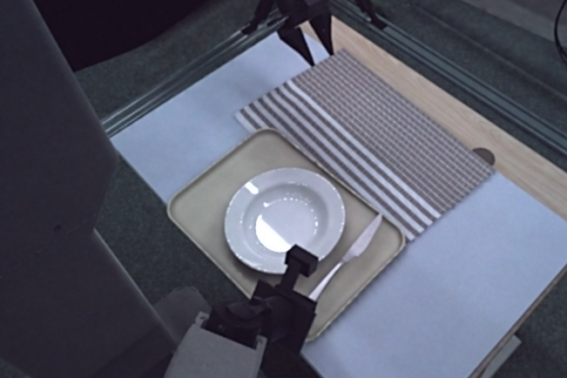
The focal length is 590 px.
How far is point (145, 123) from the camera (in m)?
1.232
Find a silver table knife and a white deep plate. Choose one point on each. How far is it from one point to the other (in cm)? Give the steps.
Silver table knife: pixel (367, 237), depth ≈ 100.9 cm
White deep plate: pixel (282, 205), depth ≈ 108.2 cm
Offset in the image plane ≈ 15.6 cm
Depth offset = 108.2 - 100.9 = 7.3 cm
Distance = √(offset in the image plane² + depth offset²) = √(15.6² + 7.3²) = 17.2 cm
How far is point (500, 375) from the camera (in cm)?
156.0
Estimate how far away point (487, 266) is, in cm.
101.1
